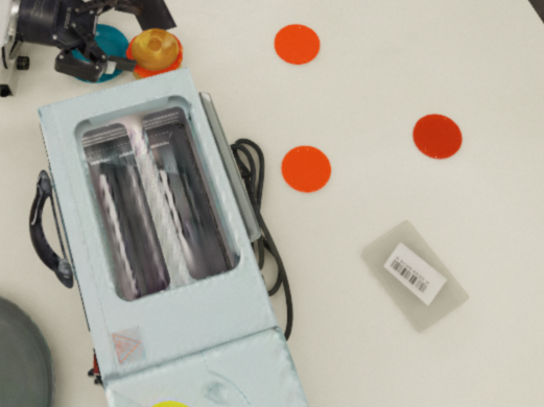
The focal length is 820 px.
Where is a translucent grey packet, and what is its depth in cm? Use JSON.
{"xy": [423, 290], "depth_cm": 99.8}
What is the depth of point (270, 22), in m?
1.215
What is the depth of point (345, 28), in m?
1.210
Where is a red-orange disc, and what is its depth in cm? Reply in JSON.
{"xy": [439, 136], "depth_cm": 112.1}
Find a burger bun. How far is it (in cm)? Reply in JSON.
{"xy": [164, 51], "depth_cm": 111.5}
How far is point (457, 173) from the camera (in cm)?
110.1
